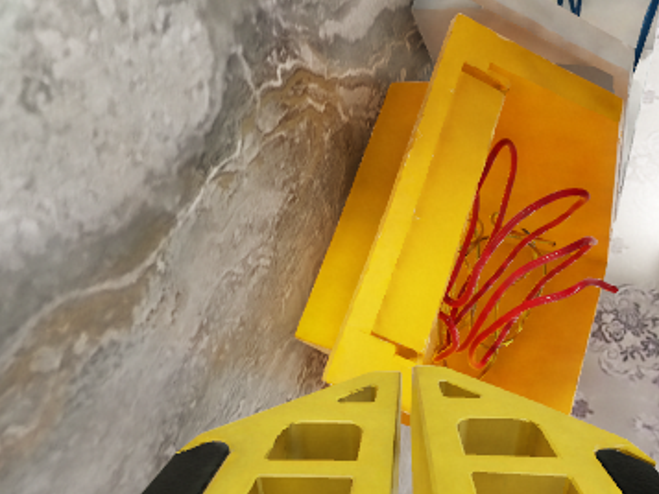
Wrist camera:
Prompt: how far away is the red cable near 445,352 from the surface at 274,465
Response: 15.7 cm

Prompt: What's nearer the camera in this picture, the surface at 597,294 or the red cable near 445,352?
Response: the red cable near 445,352

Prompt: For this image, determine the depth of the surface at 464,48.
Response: 16.8 cm

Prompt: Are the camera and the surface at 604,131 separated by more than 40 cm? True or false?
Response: false

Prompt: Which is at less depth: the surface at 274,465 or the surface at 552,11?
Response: the surface at 274,465

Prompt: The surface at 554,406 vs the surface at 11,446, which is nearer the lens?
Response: the surface at 11,446

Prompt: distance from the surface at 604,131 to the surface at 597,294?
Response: 12.6 cm

